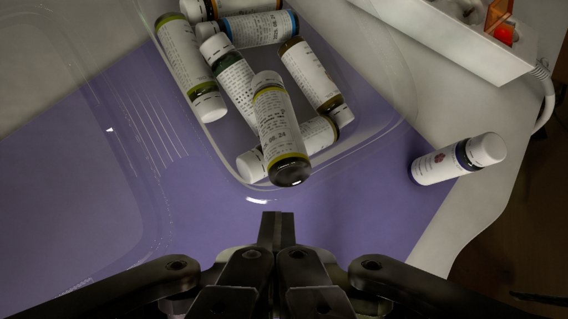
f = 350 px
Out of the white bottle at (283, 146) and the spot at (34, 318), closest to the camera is the spot at (34, 318).
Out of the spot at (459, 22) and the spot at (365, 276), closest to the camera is the spot at (365, 276).
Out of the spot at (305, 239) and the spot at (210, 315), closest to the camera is the spot at (210, 315).
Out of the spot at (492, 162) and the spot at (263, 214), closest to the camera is the spot at (263, 214).
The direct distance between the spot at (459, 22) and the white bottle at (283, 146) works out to 23 centimetres.
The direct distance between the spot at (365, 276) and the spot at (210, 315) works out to 4 centimetres.
